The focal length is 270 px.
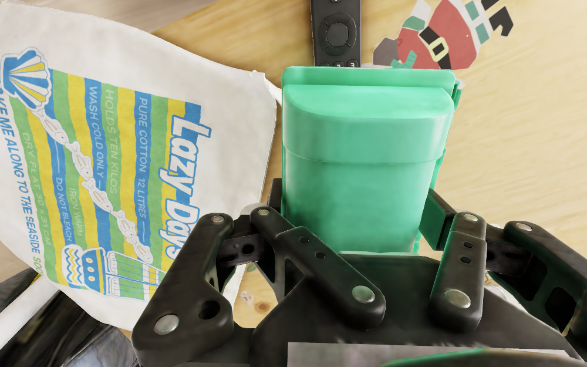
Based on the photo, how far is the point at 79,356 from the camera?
40.7 cm

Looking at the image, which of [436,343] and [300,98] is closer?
[436,343]

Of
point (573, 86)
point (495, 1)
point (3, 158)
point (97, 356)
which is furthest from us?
point (97, 356)

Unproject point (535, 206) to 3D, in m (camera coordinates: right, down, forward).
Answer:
(0.253, 0.025, 0.283)

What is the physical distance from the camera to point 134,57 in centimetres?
22.0

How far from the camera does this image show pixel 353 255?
96 mm

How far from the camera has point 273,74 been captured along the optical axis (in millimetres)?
232

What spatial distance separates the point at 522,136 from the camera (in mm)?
252

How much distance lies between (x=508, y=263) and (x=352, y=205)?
0.069 m

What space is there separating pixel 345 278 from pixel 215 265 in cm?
4.7

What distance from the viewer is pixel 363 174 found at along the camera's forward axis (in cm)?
10.3

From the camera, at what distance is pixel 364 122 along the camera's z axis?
0.304ft

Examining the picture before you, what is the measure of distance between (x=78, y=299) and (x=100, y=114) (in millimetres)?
248

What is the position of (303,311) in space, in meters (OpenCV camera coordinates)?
(0.003, 0.035, 0.074)

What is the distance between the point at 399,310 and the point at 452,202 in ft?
0.813

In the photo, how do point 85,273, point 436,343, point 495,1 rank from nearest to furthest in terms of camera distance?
point 436,343 < point 495,1 < point 85,273

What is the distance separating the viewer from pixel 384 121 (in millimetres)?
93

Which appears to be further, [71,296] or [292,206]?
[71,296]

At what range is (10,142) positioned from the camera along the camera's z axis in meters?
0.253

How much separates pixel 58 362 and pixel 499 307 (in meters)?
0.849

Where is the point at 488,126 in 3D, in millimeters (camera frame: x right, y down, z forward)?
(179, -52, 248)

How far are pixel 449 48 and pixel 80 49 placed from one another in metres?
0.299

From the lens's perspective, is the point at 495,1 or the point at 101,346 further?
the point at 101,346
